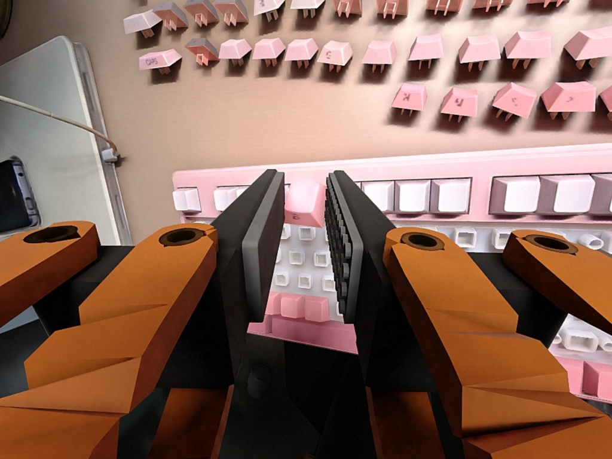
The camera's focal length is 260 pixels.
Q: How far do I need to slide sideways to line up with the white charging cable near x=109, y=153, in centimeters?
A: left: 18.9
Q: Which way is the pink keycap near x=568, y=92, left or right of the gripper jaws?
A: right
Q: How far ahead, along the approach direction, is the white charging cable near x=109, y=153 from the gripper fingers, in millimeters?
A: 153
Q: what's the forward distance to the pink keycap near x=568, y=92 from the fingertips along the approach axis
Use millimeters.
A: 39
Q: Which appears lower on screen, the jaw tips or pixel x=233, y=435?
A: pixel x=233, y=435
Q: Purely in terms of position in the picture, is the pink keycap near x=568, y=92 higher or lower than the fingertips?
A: higher
